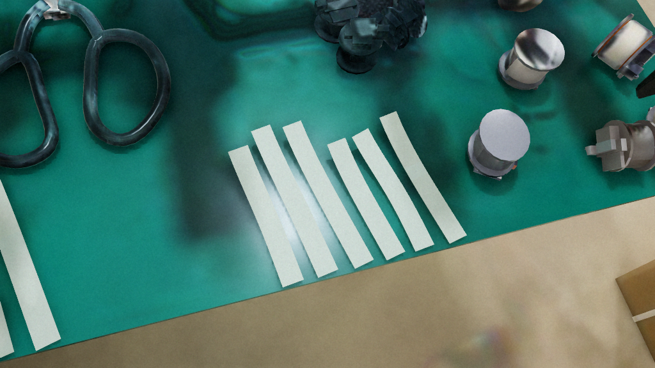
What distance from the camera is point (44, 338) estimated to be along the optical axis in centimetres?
26.5

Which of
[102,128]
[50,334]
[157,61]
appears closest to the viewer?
[50,334]

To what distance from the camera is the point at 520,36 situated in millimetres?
346

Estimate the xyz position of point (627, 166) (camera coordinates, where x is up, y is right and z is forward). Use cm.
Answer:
(1.1, 18.6, 33.0)

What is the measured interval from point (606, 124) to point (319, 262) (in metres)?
0.205

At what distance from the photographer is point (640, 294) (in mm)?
1066

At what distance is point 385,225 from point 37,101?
8.54 inches

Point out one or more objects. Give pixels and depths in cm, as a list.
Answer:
- black scissors [163,98]: 32.3 cm
- white tape strip [408,216]: 31.3 cm
- metallic spool [633,141]: 32.1 cm

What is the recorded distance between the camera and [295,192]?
1.021 ft

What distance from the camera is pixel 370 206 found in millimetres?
312

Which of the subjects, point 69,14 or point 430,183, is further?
point 69,14

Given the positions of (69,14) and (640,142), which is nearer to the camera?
(640,142)

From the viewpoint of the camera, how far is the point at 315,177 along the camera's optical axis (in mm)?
316

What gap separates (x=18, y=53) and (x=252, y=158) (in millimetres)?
159

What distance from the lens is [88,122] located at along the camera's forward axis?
12.25 inches

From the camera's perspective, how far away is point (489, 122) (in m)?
0.317

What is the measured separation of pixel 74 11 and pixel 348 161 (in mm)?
202

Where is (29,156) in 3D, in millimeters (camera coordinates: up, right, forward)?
(15, -167, 298)
